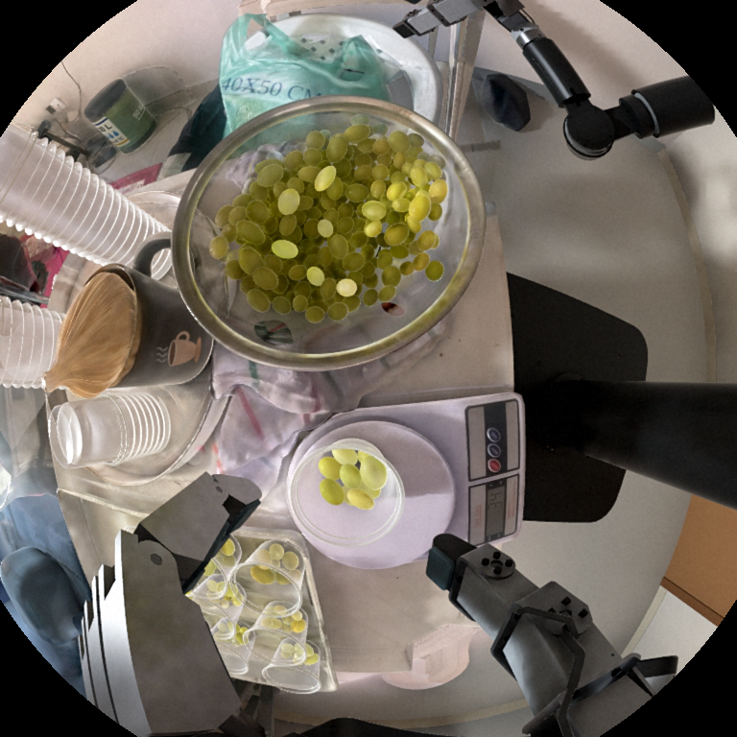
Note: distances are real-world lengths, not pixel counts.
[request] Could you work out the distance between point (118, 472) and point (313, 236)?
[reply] I'd say 38.3cm.
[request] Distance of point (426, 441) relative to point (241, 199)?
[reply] I get 27.6cm.
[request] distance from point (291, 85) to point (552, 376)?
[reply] approx 79.2cm
